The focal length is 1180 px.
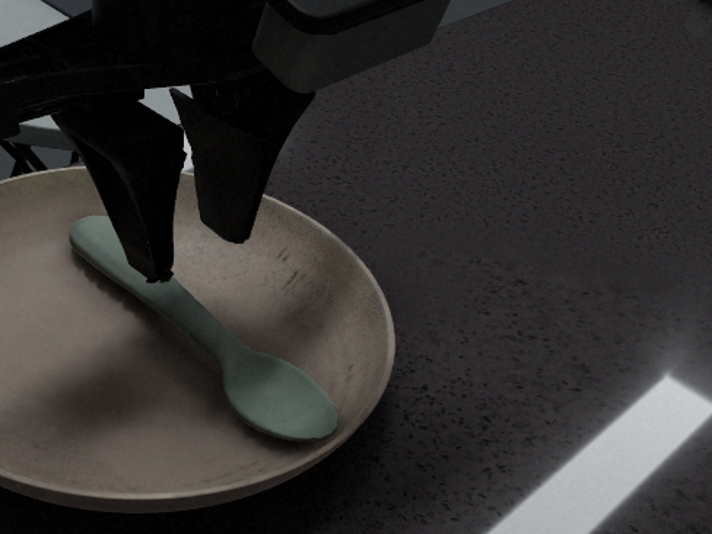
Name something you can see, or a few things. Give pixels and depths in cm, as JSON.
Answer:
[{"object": "spoon", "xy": [258, 401], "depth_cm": 44.1}]

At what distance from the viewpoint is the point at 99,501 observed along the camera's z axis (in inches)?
14.43

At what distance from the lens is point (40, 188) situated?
1.649 feet

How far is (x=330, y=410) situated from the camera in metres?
0.43

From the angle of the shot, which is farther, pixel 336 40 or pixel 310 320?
pixel 310 320

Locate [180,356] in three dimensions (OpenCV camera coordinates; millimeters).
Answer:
(-69, 35, 462)

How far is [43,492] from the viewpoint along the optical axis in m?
0.37

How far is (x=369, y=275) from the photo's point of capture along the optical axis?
48.4 centimetres

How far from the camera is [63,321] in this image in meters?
0.47

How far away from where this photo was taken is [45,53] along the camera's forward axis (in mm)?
366

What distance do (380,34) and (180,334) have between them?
0.18 meters

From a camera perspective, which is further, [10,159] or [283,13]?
[10,159]

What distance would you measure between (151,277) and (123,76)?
89mm

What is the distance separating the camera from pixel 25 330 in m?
0.46

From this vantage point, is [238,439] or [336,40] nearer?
[336,40]

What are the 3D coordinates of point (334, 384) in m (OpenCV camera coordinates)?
(-0.008, 0.046, 0.458)

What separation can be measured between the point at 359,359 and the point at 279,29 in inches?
6.58

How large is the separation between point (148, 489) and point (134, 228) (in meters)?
0.09
